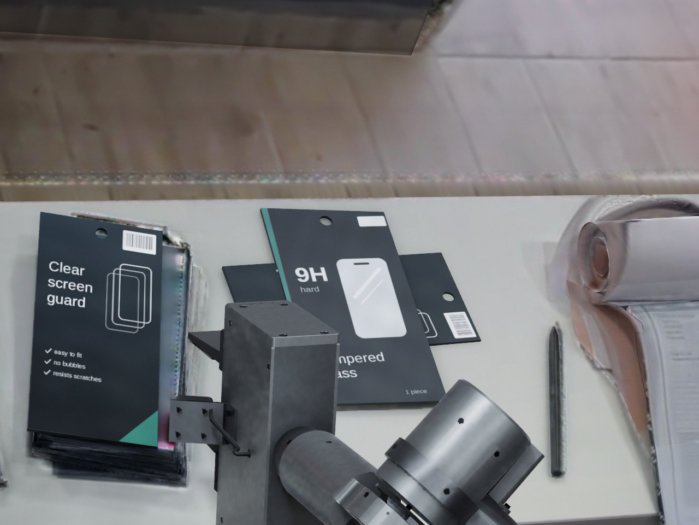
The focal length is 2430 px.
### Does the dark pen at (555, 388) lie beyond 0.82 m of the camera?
yes

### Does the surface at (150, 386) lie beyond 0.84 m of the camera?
yes

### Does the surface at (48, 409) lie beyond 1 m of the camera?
yes

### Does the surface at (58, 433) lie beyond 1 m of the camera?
yes

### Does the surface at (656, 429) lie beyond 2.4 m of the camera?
no

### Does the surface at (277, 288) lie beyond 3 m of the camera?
no

